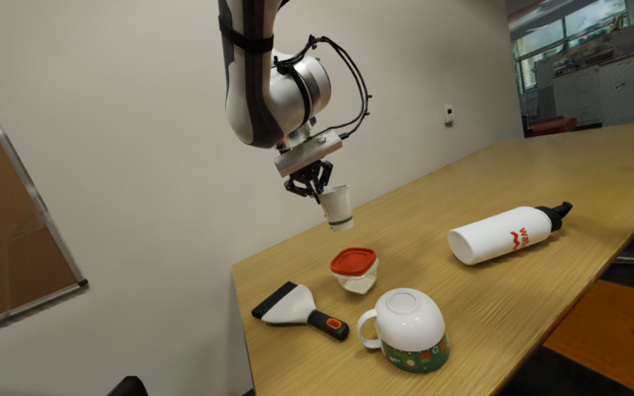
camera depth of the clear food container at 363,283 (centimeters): 56.2
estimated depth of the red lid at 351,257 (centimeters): 62.6
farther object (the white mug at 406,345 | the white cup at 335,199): white cup
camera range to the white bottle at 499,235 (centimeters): 53.7
